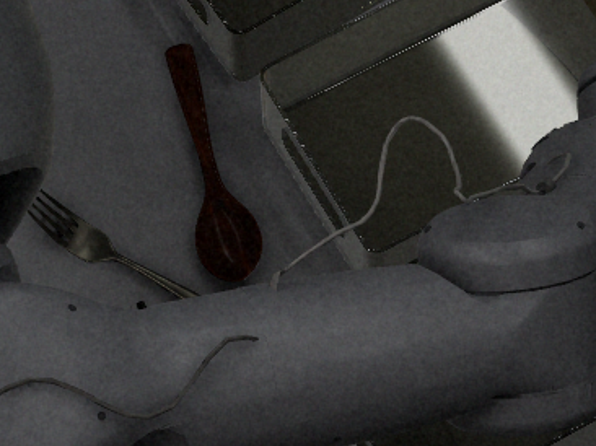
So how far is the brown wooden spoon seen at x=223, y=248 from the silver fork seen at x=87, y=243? Roughly 0.09m
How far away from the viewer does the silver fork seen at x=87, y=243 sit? Roughly 3.27m
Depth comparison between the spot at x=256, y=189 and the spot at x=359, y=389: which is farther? The spot at x=256, y=189
